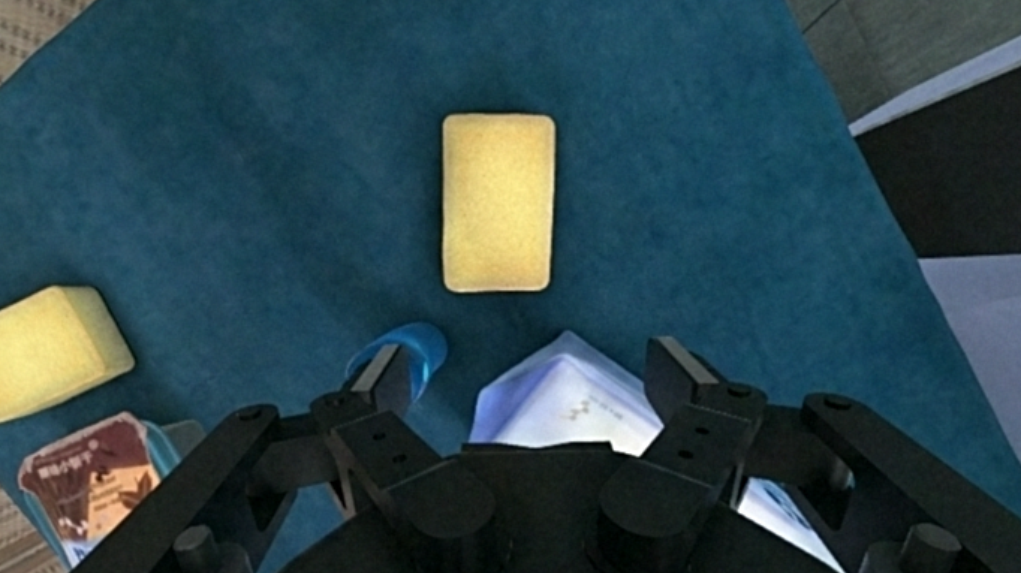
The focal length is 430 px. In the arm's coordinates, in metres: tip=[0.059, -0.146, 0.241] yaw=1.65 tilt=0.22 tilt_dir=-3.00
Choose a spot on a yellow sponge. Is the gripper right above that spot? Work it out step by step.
Yellow sponge: pixel (68, 337)
Where the gripper would land: (521, 318)
Gap right in the picture ≈ -0.325 m
Gap up in the picture ≈ 0.001 m
Picture right, in the arm's axes = (cos(yaw), sin(yaw)) = (cos(1.65), sin(1.65)) = (-0.079, 0.997)
Picture up, in the arm's axes = (-sin(yaw), cos(yaw)) = (-0.997, -0.079)
Move = gap right * picture right + gap up * picture up = -0.325 * (-0.079, 0.997) + 0.001 * (-0.997, -0.079) = (0.025, -0.324) m
Target = tip + move = (0.059, -0.146) + (0.025, -0.324) = (0.084, -0.470) m
Length of the move = sqrt(0.025^2 + (-0.324)^2) = 0.325 m
Lined up (within 0.02 m)? 0.325 >= 0.02, so no
